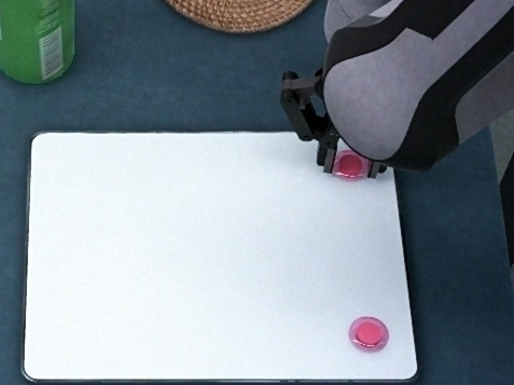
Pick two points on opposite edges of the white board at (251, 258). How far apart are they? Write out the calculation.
True span ≈ 29.9 cm
Opposite edges: (24, 258), (407, 258)
Apparent span = 407 − 24 = 383 px
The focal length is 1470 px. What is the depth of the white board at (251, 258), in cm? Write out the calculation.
Distance from the camera = focal length × true span ÷ apparent span = 1470 × 29.9 ÷ 383 = 114.8 cm
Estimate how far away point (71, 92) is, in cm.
123.8
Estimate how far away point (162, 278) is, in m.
1.138
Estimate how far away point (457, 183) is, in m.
1.194
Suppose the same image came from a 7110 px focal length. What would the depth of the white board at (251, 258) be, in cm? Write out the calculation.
Distance from the camera = focal length × true span ÷ apparent span = 7110 × 29.9 ÷ 383 = 555.1 cm
